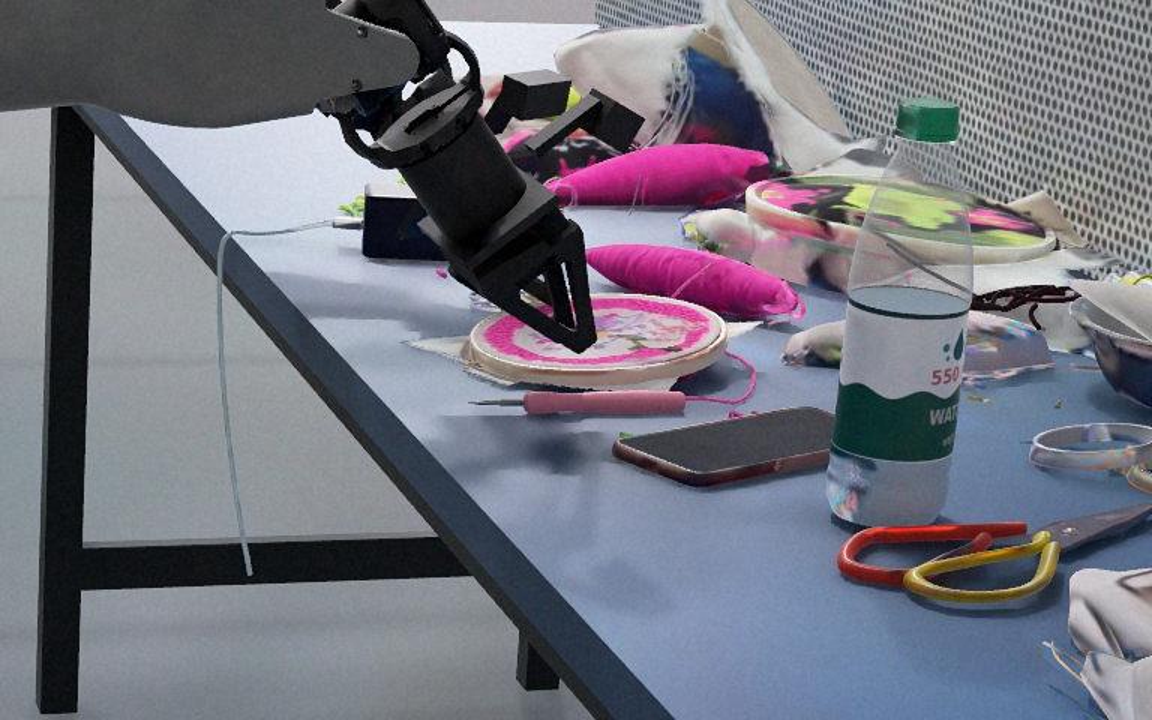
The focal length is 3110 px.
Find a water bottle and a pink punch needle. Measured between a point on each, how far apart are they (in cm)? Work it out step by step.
Water bottle: at (900, 473), depth ≈ 165.0 cm
Pink punch needle: at (539, 405), depth ≈ 183.8 cm
Gap in the image plane ≈ 19.7 cm
Depth gap = 183.8 - 165.0 = 18.8 cm
Total distance = √(gap in the image plane² + depth gap²) = √(19.7² + 18.8²) = 27.2 cm
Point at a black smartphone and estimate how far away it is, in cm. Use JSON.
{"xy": [726, 446], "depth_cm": 177.4}
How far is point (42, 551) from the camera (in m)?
3.318
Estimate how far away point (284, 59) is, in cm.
168.8
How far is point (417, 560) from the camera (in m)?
3.446
